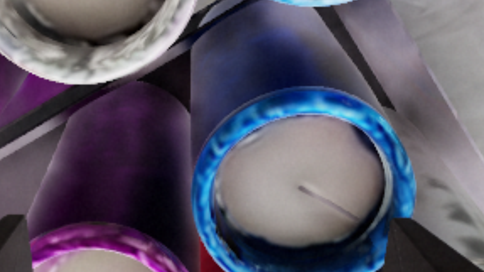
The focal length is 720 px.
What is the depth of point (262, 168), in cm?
16.9
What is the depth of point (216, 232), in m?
0.166
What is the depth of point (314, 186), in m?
0.170
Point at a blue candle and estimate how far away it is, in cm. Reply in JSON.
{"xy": [270, 87], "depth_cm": 16.4}
